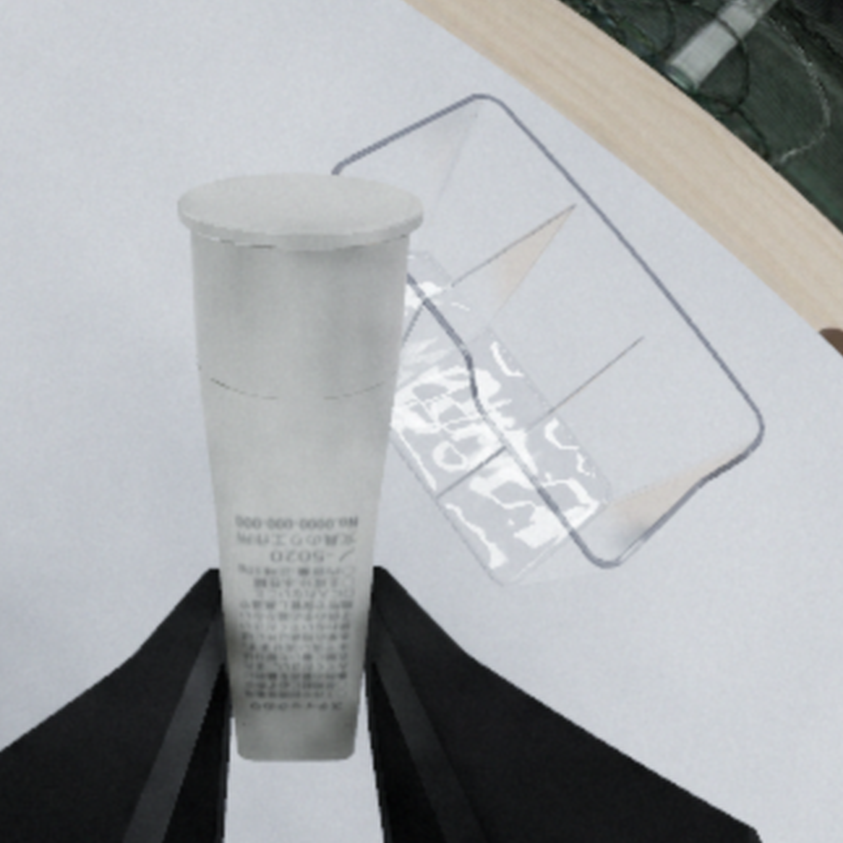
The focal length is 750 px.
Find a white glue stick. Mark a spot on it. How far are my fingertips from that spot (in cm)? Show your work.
Where the fingertips would meet: at (296, 598), depth ≈ 11.2 cm
White glue stick: at (288, 679), depth ≈ 9.8 cm
Forward = object depth - fingertip depth = 9.8 - 11.2 = -1.4 cm
Right of the fingertips ≈ -0.1 cm
Down from the fingertips ≈ 0.8 cm
Distance = sqrt(forward^2 + right^2 + down^2) = sqrt((-1.4)^2 + (-0.1)^2 + 0.8^2) = 1.6 cm
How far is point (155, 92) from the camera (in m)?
0.322
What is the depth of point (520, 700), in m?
0.064
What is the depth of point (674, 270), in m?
0.313
